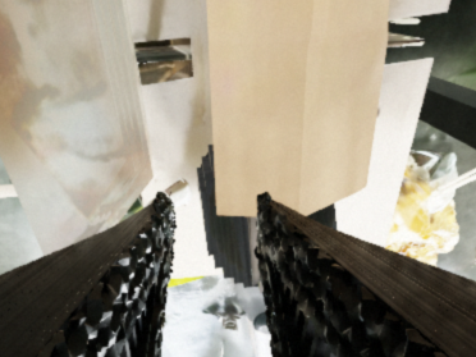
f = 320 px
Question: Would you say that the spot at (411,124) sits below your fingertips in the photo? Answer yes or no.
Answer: No.

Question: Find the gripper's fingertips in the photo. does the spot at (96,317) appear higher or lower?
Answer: In the photo, the spot at (96,317) appears lower than the gripper's fingertips.

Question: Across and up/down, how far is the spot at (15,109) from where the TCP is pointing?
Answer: Lining the jaws up with the spot at (15,109) requires a translation of 104mm to the left and 10mm up.

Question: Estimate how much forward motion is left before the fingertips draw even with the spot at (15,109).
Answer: The along-axis distance from the fingertips to the spot at (15,109) works out to 83mm.

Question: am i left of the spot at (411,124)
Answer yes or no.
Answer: Yes

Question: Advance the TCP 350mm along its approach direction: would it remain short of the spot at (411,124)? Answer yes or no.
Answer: No

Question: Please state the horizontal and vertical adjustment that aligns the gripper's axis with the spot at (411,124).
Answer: The in-plane displacement from the gripper axis to the spot at (411,124) amounts to 152mm to the right and 20mm down.

